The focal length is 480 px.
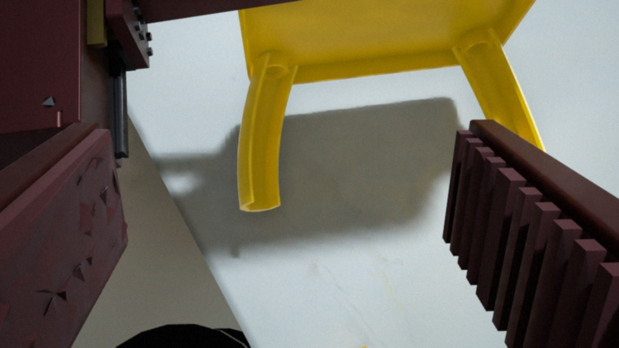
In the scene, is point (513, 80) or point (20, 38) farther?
point (513, 80)

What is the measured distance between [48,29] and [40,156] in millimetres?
136

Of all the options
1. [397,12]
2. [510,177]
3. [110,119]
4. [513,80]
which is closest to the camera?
[510,177]

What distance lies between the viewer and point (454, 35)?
0.293 metres

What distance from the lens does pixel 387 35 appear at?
282mm

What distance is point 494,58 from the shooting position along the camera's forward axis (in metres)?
0.295

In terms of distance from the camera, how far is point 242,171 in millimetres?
269

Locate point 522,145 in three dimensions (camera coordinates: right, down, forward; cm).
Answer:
(3.0, -0.4, 6.8)

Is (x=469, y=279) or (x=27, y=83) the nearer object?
(x=469, y=279)

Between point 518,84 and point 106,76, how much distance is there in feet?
0.742

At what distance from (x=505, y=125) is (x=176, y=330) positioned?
1.540 ft

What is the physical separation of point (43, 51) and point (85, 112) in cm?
2.7

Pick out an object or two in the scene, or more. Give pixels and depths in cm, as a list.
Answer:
- yellow leg [500,106]: 30.2 cm

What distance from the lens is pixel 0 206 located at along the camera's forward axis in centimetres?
5.0

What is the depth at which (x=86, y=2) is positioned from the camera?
7.47 inches

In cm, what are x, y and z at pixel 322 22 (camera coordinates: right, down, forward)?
(0.7, -8.2, 26.1)

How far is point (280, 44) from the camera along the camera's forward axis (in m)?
0.273

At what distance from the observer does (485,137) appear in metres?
0.074
